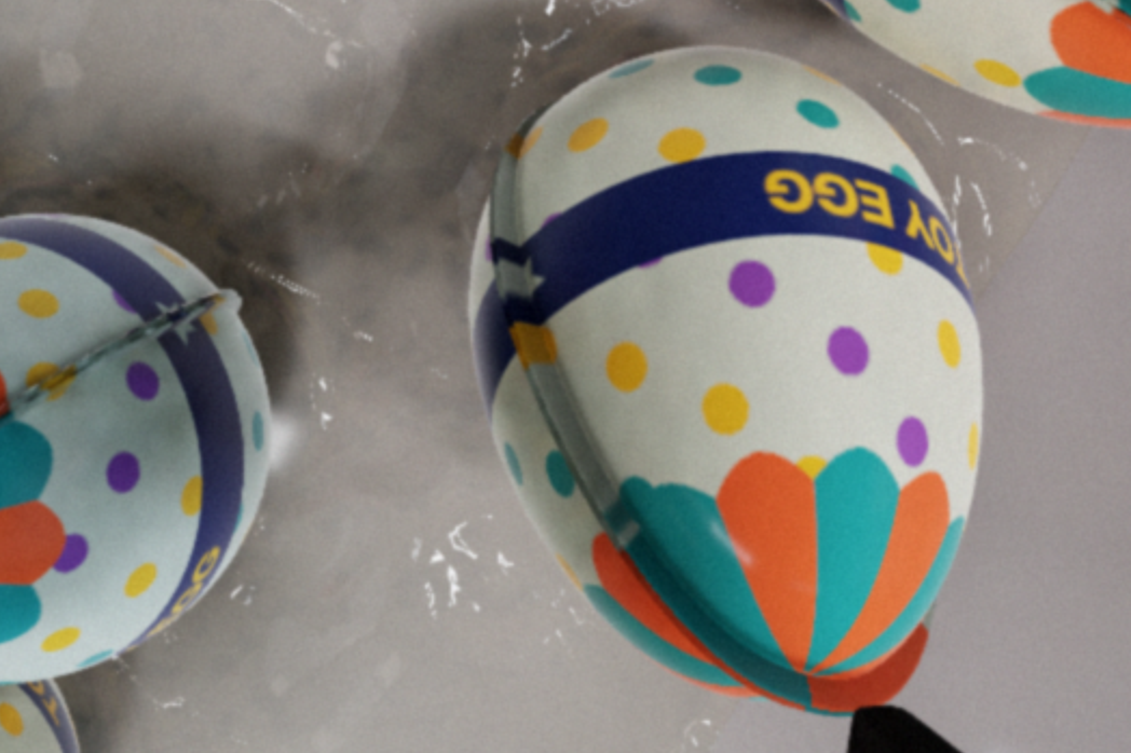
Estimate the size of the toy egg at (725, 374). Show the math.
True span ~ 5.9 cm
Endpoints: (725, 47), (725, 694)
Span in pixels = 694 - 47 = 647 px
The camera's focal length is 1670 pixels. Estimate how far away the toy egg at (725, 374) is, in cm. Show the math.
Distance = focal length * true span / span in pixels = 1670 * 5.9 / 647 = 15.2 cm
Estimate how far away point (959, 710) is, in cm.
20.4
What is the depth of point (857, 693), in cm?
14.2
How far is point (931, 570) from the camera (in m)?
0.141
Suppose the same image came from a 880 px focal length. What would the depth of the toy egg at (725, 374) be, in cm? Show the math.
Distance = focal length * true span / span in pixels = 880 * 5.9 / 647 = 8.0 cm
